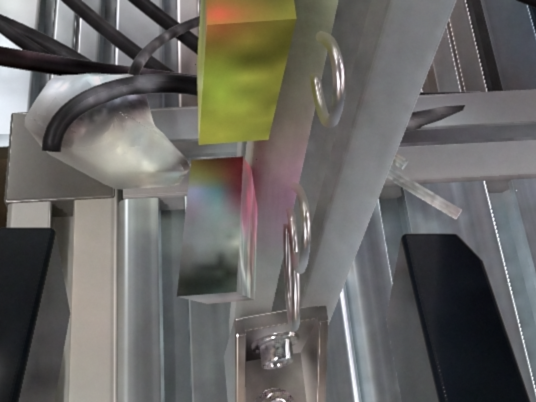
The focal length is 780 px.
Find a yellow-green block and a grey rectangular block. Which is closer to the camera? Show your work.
Yellow-green block: at (234, 28), depth ≈ 10.1 cm
Grey rectangular block: at (217, 228), depth ≈ 13.6 cm
Depths: 10.1 < 13.6
Answer: yellow-green block
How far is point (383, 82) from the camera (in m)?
0.138
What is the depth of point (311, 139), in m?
0.168
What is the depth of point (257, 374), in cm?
24.6
